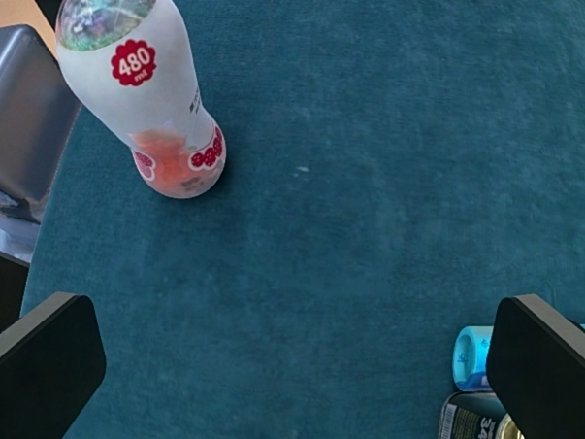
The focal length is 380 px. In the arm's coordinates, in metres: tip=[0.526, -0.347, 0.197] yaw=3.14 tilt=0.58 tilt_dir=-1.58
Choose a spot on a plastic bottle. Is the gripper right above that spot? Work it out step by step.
Plastic bottle: at (119, 23)
Spot straight below the gripper: (300, 338)
Error right in the image ~ -0.074 m
Error up in the image ~ 0.114 m
Image right, in the arm's axes = (cos(yaw), sin(yaw)) = (cos(3.14), sin(3.14)) = (-1.000, 0.002)
Image up, in the arm's axes = (-sin(yaw), cos(yaw)) = (-0.002, -1.000)
Move = error right * image right + error up * image up = -0.074 * (-1.000, 0.002) + 0.114 * (-0.002, -1.000) = (0.074, -0.114) m
New position = tip + move = (0.526, -0.347) + (0.074, -0.114) = (0.600, -0.461) m
Distance to move = sqrt(0.074**2 + (-0.114)**2) = 0.136 m
Lined up (within 0.02 m)? 0.136 >= 0.02, so no
